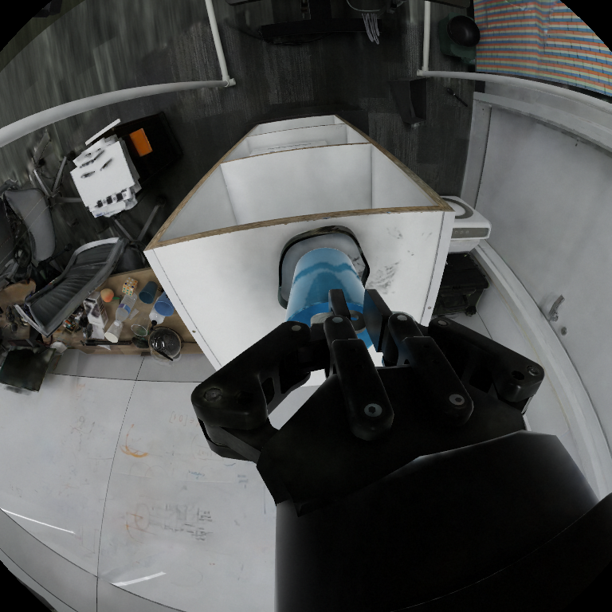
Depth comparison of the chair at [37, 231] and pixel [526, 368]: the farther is the chair at [37, 231].
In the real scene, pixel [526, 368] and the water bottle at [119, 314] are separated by one thousand three hundred fifty-six millimetres, point to point.
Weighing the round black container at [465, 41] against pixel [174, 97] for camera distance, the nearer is the round black container at [465, 41].
